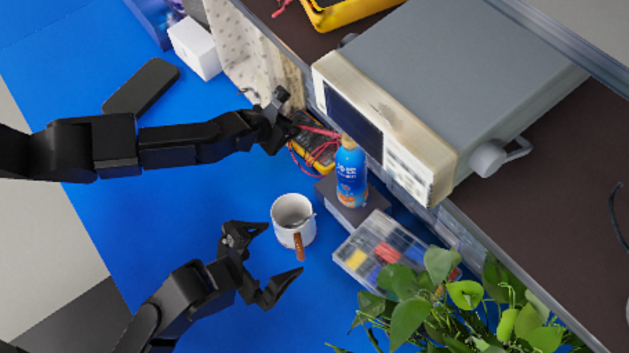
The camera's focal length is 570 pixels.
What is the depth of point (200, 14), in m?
1.428
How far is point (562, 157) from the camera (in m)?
0.685
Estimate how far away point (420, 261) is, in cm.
101.5
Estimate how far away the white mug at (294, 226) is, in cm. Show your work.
Real size ≈ 13.4 cm
Endpoints: (286, 193), (303, 260)
Apparent size = sqrt((303 - 286)^2 + (260 - 193)^2) = 69 px
Depth = focal length * real size / apparent size = 570 * 13.4 / 69 = 110.7 cm
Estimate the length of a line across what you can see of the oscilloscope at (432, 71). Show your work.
Real size ≈ 23.6 cm
Endpoints: (379, 21), (522, 155)
Apparent size = sqrt((522 - 379)^2 + (155 - 21)^2) = 196 px
